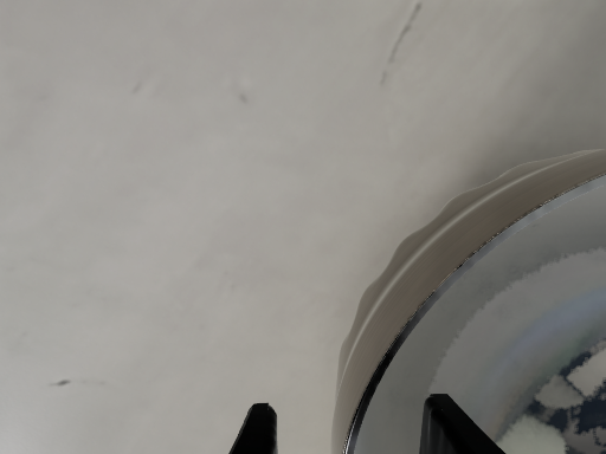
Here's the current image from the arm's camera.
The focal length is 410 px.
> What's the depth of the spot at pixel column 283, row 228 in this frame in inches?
about 5.5 in
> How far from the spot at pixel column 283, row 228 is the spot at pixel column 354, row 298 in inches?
about 1.5 in
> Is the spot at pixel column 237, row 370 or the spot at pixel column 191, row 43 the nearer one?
the spot at pixel column 191, row 43
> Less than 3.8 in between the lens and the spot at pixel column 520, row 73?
no
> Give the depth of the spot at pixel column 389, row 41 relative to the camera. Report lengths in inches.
about 4.9 in
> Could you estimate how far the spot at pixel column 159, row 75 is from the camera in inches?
about 4.8 in
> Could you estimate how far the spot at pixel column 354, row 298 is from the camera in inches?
about 5.9 in
